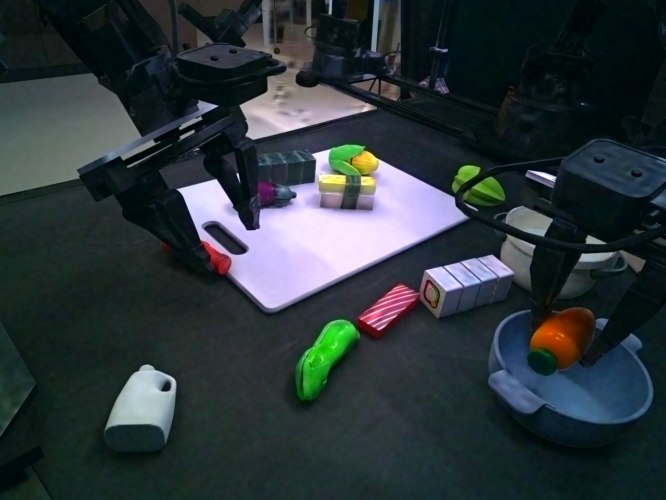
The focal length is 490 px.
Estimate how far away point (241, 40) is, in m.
0.94
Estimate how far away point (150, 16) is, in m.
0.38
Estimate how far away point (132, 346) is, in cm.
43.1
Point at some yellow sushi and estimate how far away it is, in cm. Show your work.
Position in the image: (350, 195)
Opposite edges: (319, 190), (375, 193)
Apparent size = √((375 - 319)² + (193 - 190)²) = 56 px
Real size ≈ 7.4 cm
Depth = focal length · real size / apparent size = 490 · 7.4 / 56 = 64.8 cm
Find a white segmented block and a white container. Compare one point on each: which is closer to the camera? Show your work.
White segmented block: at (497, 292), depth ≈ 51.6 cm
White container: at (127, 424), depth ≈ 33.2 cm
Compare the depths: 33.2 < 51.6
Answer: white container
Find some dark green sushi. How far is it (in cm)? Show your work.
Position in the image: (295, 161)
Opposite edges: (289, 151), (296, 184)
Apparent size = √((296 - 289)² + (184 - 151)²) = 34 px
Real size ≈ 4.9 cm
Depth = focal length · real size / apparent size = 490 · 4.9 / 34 = 70.6 cm
